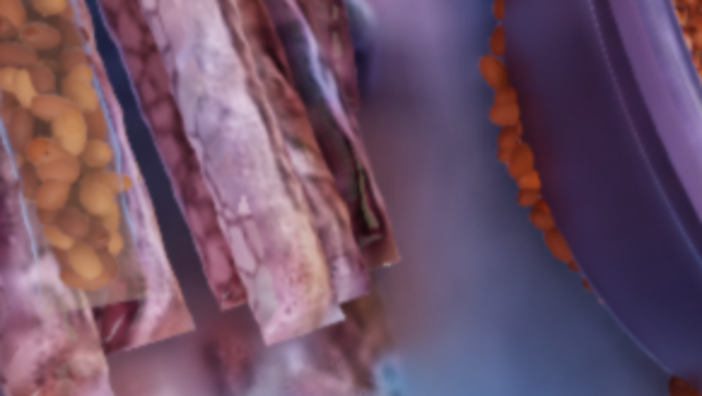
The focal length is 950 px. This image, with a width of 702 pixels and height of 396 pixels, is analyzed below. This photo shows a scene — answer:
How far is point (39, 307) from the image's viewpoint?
0.204m

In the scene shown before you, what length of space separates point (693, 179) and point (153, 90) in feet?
0.431

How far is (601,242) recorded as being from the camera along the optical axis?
28.9 centimetres

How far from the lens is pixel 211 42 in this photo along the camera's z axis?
226 mm

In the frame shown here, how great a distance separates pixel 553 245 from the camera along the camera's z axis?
12.28 inches

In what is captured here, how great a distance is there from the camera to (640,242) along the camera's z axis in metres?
0.268

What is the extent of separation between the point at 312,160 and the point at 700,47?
206mm

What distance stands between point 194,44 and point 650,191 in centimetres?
12.3

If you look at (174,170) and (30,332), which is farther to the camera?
(174,170)

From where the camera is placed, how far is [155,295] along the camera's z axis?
22.1cm

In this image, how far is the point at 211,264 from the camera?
0.774 feet

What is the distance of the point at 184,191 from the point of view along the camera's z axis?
0.240 metres

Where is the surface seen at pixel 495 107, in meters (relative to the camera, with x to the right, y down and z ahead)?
(0.048, -0.029, 0.311)

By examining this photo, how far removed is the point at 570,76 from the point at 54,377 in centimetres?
16.1

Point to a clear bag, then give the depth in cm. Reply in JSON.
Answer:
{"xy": [44, 95], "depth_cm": 20.3}

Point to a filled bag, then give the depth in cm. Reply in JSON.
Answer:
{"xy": [273, 208], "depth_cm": 21.9}

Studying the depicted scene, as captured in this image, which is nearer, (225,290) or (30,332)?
(30,332)

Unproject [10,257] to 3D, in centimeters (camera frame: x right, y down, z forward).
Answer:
(-7.1, 1.3, 20.5)
